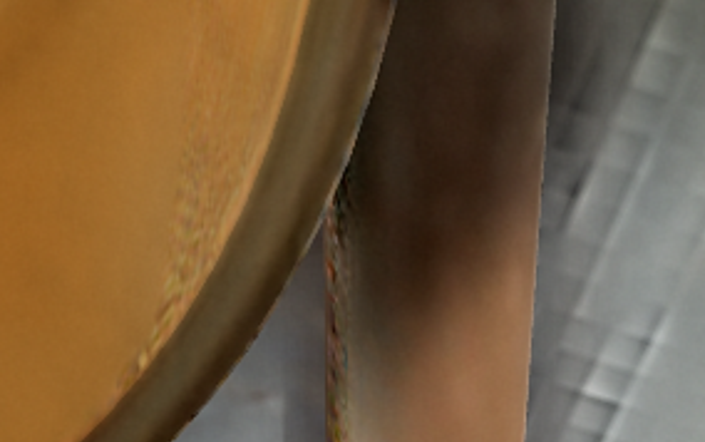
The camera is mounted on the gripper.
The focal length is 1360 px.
Between pixel 331,244 and pixel 696,391, the one more in the foreground is pixel 331,244.
Pixel 696,391 and pixel 177,147 are 10.1 cm apart.
From the viewpoint of this photo, pixel 671,11 is 17.6 cm away.
Of the two, pixel 55,286 and pixel 239,58, the farther is pixel 55,286.
Pixel 177,147 sits 13.4 cm from the camera.
